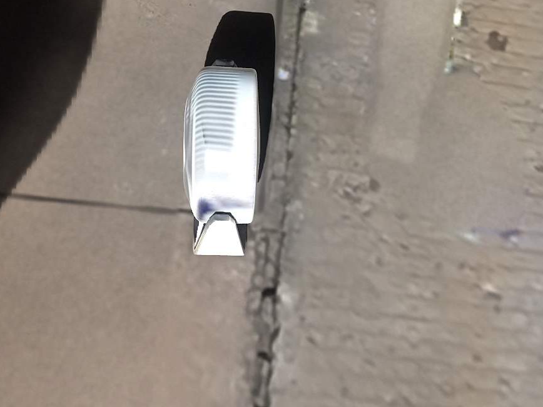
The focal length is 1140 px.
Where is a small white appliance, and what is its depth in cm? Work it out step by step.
Pixel: (231, 197)
Edges: (221, 59), (221, 255)
Apparent size = 255 - 59 = 196 px
True size ~ 21.8 cm
Distance = focal length * true size / apparent size = 1140 * 21.8 / 196 = 126.8 cm
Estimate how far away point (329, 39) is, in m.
1.443
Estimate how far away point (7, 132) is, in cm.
135.7
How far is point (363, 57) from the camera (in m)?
1.439
